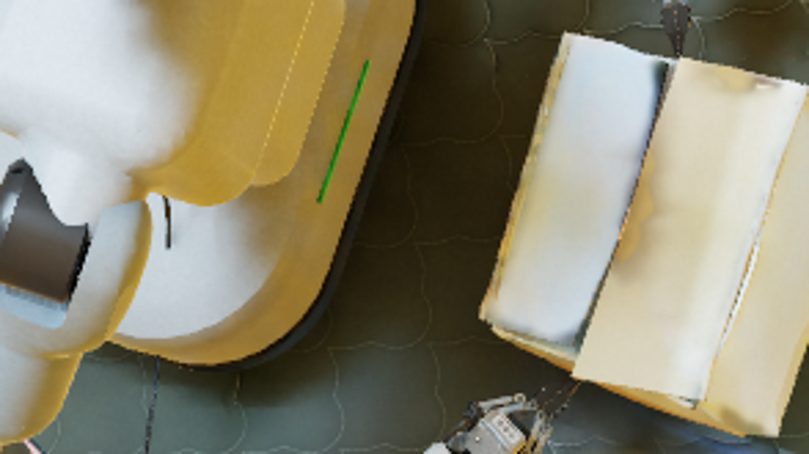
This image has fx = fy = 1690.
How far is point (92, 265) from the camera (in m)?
1.243
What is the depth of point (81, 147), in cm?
124.6
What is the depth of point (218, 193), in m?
1.356
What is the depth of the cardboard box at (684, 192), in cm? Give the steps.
Actual span: about 32.6 cm
Endpoints: (625, 395), (722, 66)
Span in pixels = sqrt((722 - 625)^2 + (395 - 66)^2) = 343 px
Depth = focal length * actual span / span in pixels = 1690 * 32.6 / 343 = 160.6 cm
